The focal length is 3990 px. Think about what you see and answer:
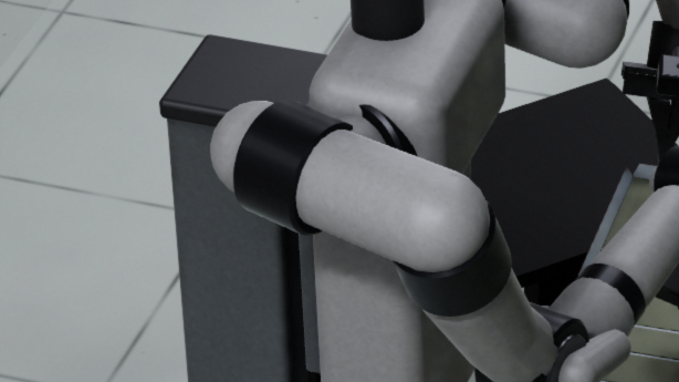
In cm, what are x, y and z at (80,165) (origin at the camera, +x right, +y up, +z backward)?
(-35.1, 3.4, -540.2)

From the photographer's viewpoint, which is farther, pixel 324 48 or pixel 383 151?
pixel 324 48

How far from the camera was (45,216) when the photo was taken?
5309mm

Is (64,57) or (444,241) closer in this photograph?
(444,241)

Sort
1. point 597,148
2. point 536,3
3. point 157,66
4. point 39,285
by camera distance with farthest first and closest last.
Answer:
point 157,66 → point 39,285 → point 597,148 → point 536,3

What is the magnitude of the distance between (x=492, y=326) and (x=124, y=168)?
2.258m

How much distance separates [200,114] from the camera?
3316 millimetres

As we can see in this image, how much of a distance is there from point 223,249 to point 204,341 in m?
0.108

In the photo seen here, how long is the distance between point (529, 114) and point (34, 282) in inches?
37.76

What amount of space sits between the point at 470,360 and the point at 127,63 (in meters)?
2.412

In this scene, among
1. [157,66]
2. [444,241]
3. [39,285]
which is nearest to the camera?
[444,241]

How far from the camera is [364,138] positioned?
123.93 inches

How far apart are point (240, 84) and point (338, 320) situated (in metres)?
0.214

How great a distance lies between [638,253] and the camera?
11.236 ft

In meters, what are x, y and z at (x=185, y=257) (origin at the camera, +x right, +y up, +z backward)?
(-0.132, -0.057, -3.417)

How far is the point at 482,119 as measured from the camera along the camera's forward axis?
3302mm

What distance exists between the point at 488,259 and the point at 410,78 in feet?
0.578

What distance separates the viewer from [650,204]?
11.390ft

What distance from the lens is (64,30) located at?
567.6 cm

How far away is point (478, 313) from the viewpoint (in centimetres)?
315.3

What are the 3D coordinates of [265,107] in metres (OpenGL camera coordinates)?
(-0.059, 0.066, -3.191)

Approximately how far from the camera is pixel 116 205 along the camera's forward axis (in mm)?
5323

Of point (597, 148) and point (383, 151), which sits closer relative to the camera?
point (383, 151)
